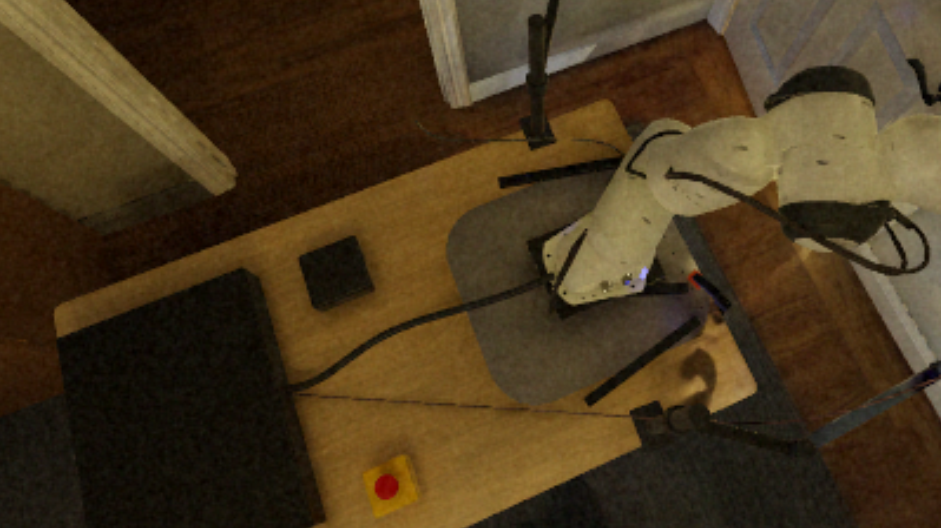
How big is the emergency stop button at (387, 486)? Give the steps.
True size ≈ 8.5 cm
Edges: (368, 495), (414, 475)
Size in pixels = √((414 - 368)² + (495 - 475)²) = 50 px
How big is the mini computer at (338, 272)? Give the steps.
True size ≈ 12.1 cm
Edges: (306, 284), (367, 263)
Size in pixels = √((367 - 306)² + (284 - 263)²) = 65 px
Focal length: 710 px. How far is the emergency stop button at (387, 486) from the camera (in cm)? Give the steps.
Distance from the camera = focal length × true size / size in pixels = 710 × 8.5 / 50 = 120.7 cm
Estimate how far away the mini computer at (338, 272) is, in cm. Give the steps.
Distance from the camera = focal length × true size / size in pixels = 710 × 12.1 / 65 = 132.2 cm
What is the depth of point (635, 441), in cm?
131.3
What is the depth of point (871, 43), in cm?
168.9
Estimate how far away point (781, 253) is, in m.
2.27
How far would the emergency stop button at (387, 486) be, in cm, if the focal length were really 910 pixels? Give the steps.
Distance from the camera = focal length × true size / size in pixels = 910 × 8.5 / 50 = 154.7 cm
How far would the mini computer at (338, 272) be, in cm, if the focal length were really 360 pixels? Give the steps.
Distance from the camera = focal length × true size / size in pixels = 360 × 12.1 / 65 = 67.0 cm
